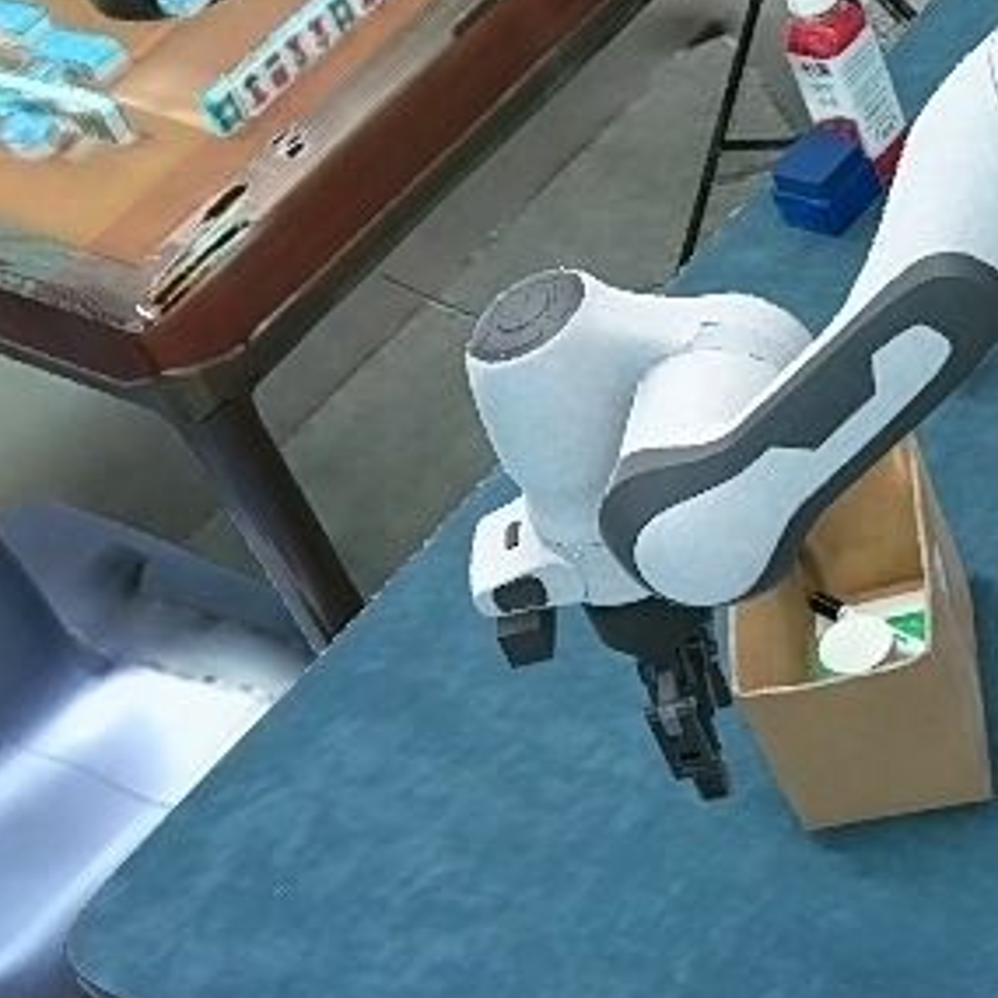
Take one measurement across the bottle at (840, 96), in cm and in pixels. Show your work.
True size ≈ 7.2 cm
Opposite edges: (809, 109), (889, 78)
Size in pixels = √((889 − 809)² + (109 − 78)²) = 86 px
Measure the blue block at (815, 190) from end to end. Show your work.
True size ≈ 9.6 cm
Opposite edges: (782, 223), (859, 147)
Size in pixels = √((859 − 782)² + (223 − 147)²) = 108 px
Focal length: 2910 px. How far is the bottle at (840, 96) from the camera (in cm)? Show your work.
Distance from the camera = focal length × true size / size in pixels = 2910 × 7.2 / 86 = 243.6 cm
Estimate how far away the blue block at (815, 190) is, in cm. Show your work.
Distance from the camera = focal length × true size / size in pixels = 2910 × 9.6 / 108 = 258.7 cm
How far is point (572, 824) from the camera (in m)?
2.082
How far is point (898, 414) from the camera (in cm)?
139.4
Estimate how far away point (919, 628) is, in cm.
209.3
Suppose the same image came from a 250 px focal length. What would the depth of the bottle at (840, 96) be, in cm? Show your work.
Distance from the camera = focal length × true size / size in pixels = 250 × 7.2 / 86 = 20.9 cm
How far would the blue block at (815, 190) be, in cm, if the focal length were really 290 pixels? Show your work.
Distance from the camera = focal length × true size / size in pixels = 290 × 9.6 / 108 = 25.8 cm
